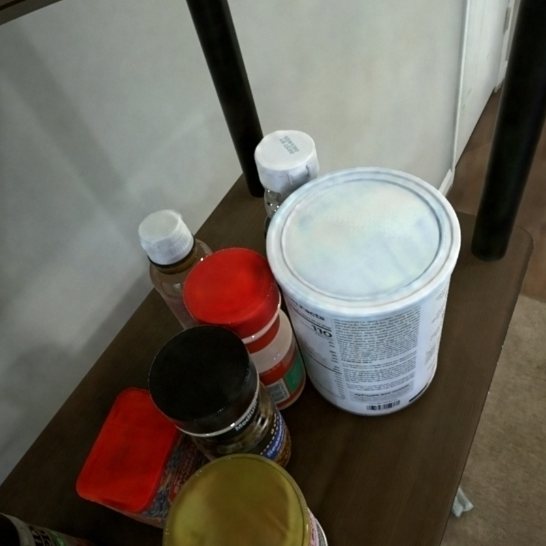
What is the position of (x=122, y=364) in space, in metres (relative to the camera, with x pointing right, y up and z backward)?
(-0.125, -0.076, -0.413)

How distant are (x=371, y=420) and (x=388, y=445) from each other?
2.1 centimetres

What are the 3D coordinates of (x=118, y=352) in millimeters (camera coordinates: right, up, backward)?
(-131, -68, -421)

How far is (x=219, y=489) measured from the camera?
23.8cm

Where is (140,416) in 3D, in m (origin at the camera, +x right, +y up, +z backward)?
(-0.078, -0.085, -0.294)

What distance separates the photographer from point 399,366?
287 mm

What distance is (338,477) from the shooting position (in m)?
0.325

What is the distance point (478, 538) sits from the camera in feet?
3.886

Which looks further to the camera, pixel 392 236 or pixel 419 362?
pixel 419 362

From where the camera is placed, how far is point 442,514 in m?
0.300

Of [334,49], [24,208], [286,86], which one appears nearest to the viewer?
[24,208]

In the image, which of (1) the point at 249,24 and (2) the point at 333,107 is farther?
(2) the point at 333,107

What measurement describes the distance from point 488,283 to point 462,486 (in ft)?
3.559

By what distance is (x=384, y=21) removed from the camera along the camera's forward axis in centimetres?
96.3

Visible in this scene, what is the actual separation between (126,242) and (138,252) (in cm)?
2.4

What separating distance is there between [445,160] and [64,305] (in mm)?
1581

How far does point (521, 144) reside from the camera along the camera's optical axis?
0.995 ft

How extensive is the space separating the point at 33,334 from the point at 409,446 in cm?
36.4

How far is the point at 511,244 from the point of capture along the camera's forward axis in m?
0.407

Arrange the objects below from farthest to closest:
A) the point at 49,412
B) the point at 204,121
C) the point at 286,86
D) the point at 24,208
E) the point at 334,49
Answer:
1. the point at 334,49
2. the point at 286,86
3. the point at 204,121
4. the point at 49,412
5. the point at 24,208

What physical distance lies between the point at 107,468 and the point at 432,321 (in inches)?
7.91

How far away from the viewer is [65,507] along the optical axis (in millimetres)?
350
